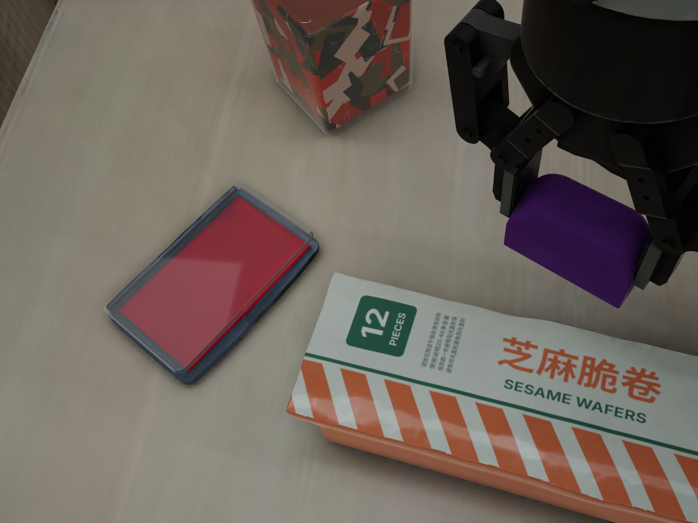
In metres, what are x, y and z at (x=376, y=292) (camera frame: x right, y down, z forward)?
(0.015, 0.017, 0.425)

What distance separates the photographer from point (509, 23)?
28.8cm

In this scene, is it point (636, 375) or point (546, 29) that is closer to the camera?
point (546, 29)

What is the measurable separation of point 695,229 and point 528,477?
5.73 inches

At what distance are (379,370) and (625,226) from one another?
0.478ft

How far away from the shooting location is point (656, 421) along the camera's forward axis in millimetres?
372

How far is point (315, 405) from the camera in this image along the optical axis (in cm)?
39.4

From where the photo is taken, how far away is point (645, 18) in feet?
0.652

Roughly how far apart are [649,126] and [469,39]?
7.4cm

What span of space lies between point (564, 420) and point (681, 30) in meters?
0.226

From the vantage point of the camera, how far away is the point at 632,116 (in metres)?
0.230

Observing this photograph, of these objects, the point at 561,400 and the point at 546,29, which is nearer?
the point at 546,29

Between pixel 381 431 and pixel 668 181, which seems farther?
pixel 381 431

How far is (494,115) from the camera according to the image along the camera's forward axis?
329 mm

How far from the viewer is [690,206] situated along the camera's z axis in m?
0.300

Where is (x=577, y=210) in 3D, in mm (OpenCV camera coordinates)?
(100, -23, 332)

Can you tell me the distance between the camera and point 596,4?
19.5cm
